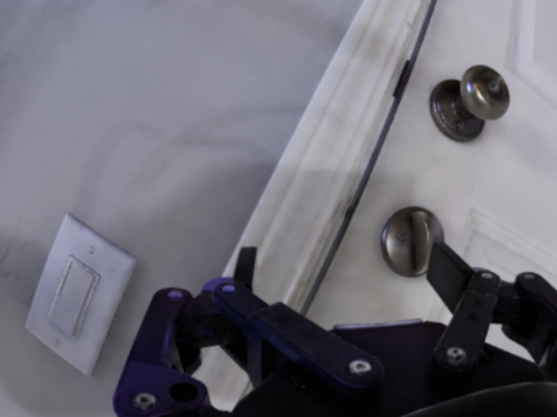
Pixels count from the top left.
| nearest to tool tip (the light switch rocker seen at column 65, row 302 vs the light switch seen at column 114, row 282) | light switch |
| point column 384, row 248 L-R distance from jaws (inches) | right: 2 |
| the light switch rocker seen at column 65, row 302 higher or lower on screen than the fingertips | lower |
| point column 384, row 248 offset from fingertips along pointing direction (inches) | 3 |
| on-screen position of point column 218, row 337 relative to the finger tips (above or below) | below |
